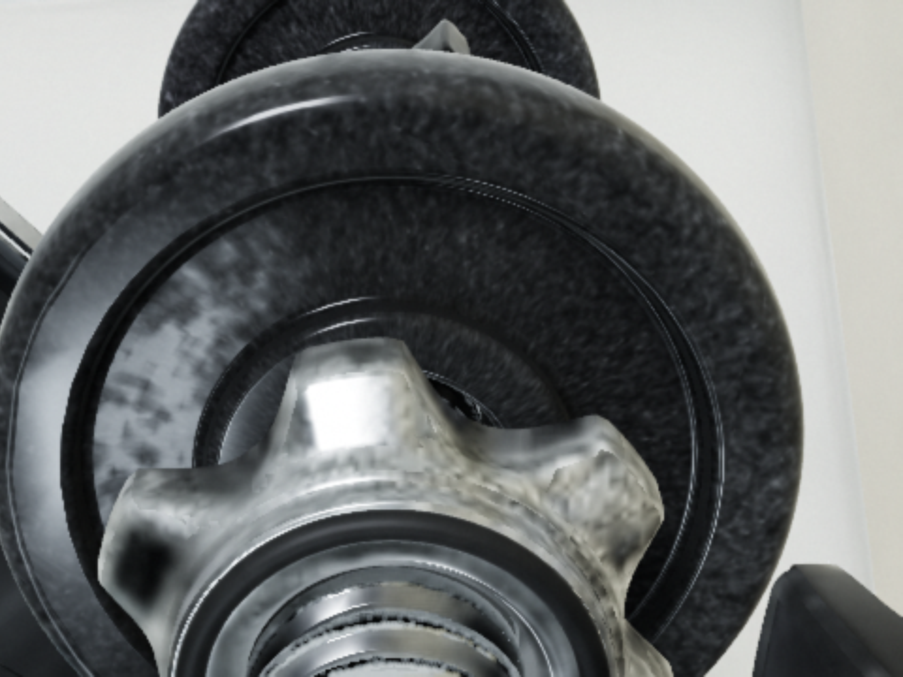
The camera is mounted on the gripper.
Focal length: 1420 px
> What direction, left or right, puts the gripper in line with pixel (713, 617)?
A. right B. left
A. right
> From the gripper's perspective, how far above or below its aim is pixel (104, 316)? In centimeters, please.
Up 2 cm
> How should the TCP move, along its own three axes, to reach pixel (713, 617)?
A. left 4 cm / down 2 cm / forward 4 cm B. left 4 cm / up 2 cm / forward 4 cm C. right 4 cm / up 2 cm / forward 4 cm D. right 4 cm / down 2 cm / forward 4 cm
D. right 4 cm / down 2 cm / forward 4 cm
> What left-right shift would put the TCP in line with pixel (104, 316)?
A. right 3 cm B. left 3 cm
B. left 3 cm
